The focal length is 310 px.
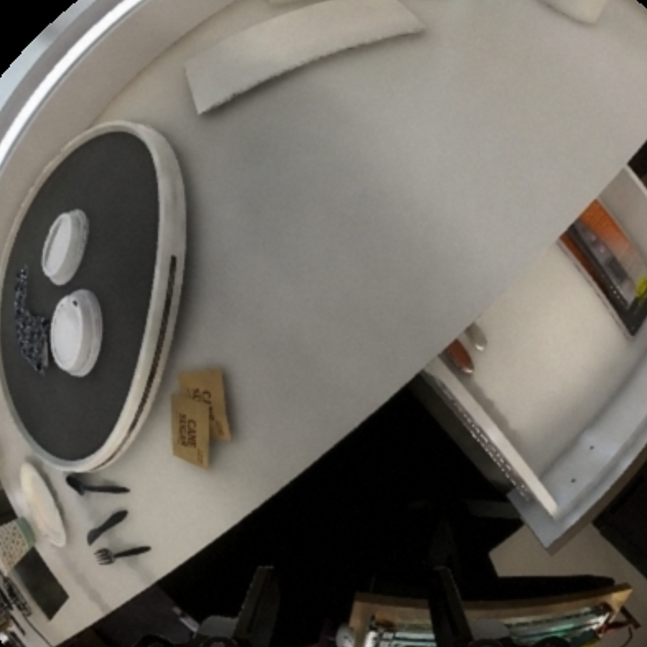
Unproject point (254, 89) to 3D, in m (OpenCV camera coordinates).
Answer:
(-0.082, -0.258, 0.275)

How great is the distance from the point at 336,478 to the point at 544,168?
1132 mm

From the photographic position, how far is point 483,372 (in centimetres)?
34.7

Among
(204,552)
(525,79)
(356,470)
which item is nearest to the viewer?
(525,79)

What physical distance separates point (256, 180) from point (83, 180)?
259mm

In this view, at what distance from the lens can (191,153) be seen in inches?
11.10

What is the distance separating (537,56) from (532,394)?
17.05 inches

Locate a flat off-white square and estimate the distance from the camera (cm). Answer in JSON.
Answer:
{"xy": [330, 30], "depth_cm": 25.3}

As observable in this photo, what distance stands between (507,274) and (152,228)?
308 mm

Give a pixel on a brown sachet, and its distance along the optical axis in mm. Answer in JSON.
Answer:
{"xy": [203, 382], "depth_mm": 250}

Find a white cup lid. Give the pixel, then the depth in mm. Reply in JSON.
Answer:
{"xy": [84, 338], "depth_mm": 247}

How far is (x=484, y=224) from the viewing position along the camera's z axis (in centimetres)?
21.7

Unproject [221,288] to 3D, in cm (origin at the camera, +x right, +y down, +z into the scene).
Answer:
(-8.7, -3.1, 25.8)

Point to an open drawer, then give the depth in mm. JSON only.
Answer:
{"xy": [586, 407], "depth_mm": 309}

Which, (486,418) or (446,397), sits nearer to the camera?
(486,418)

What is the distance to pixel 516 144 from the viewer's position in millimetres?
215

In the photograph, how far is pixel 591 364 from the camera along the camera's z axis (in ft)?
1.025

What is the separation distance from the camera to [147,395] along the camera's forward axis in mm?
248

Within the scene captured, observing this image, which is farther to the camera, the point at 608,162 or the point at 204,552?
the point at 204,552

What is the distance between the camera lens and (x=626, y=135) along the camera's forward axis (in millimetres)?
186

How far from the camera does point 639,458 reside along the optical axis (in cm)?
19.6
